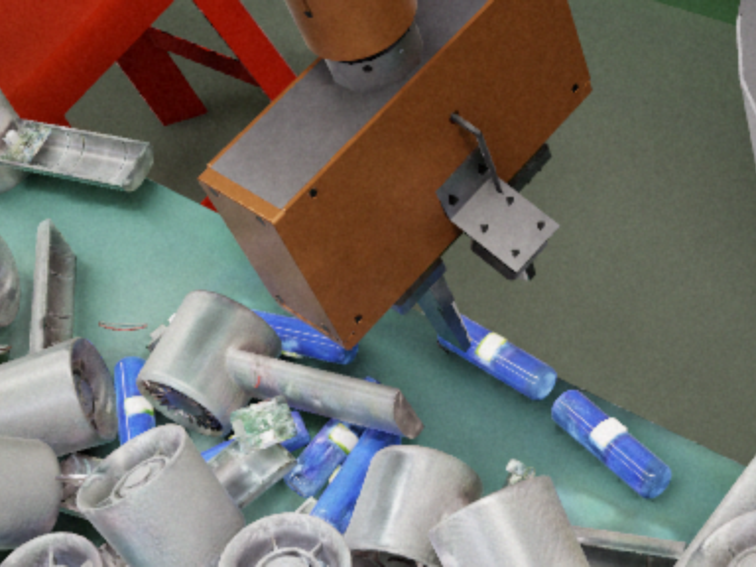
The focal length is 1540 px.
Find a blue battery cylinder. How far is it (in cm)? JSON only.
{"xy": [526, 369], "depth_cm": 71.1}
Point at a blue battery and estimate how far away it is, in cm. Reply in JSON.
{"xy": [581, 414], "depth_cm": 68.8}
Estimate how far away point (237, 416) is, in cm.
70.6
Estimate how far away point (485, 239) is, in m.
0.610
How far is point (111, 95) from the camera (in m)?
2.099
